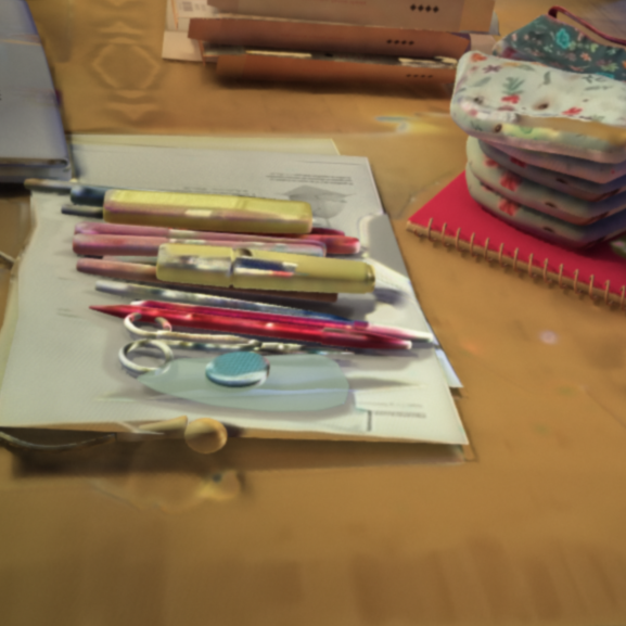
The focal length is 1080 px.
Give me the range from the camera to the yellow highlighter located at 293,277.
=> 57.2 centimeters or so.
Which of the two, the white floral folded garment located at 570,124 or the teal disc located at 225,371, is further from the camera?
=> The white floral folded garment sits farther back.
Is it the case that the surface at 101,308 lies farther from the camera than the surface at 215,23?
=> No.
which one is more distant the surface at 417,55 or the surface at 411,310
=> The surface at 417,55 is the farther one.
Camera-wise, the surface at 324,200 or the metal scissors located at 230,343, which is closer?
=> The metal scissors located at 230,343 is nearer the lens.
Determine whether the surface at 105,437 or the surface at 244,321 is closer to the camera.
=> The surface at 105,437 is in front.
